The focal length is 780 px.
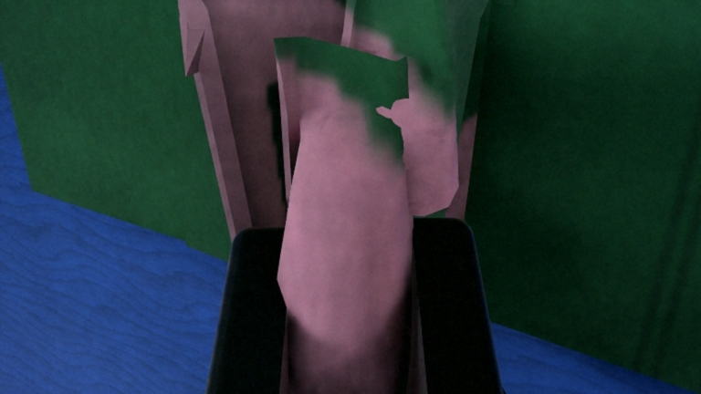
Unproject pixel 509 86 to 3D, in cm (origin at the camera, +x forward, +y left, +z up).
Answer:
(16.2, -3.3, 2.3)

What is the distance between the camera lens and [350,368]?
0.227ft

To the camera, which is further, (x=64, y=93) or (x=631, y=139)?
(x=64, y=93)

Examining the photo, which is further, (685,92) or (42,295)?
(42,295)

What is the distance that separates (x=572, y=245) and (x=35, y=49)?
0.158m

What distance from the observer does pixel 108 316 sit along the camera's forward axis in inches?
11.44

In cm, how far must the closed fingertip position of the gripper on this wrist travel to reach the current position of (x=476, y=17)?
6.7

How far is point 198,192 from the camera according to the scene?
0.673ft

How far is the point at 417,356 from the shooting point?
0.070 m

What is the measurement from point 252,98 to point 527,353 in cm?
12.7

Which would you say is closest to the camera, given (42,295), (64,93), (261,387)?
(261,387)

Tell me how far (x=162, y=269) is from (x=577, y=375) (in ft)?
0.457

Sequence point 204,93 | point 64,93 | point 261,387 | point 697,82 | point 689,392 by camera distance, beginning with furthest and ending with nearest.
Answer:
1. point 64,93
2. point 689,392
3. point 697,82
4. point 204,93
5. point 261,387

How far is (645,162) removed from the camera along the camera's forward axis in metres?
0.153

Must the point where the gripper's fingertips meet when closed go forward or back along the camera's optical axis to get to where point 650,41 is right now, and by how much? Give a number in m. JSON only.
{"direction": "forward", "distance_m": 0.056}

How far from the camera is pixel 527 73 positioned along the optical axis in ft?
0.520

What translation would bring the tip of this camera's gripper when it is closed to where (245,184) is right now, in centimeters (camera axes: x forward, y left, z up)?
(1.2, 1.4, 1.2)

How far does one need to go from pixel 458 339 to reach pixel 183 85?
14.3 cm

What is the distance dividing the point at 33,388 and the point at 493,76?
273 millimetres

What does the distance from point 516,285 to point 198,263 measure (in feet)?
0.368

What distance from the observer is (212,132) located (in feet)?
0.314

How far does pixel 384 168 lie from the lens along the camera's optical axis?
0.070 meters

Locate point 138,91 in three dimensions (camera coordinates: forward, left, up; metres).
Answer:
(0.204, 0.056, 0.028)

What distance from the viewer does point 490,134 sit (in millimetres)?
168

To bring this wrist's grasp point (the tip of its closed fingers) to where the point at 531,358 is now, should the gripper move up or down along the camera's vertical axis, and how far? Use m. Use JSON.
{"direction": "down", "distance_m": 0.031}

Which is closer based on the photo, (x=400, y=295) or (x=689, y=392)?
(x=400, y=295)

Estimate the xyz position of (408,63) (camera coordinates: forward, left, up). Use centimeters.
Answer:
(7.7, -0.6, 1.3)
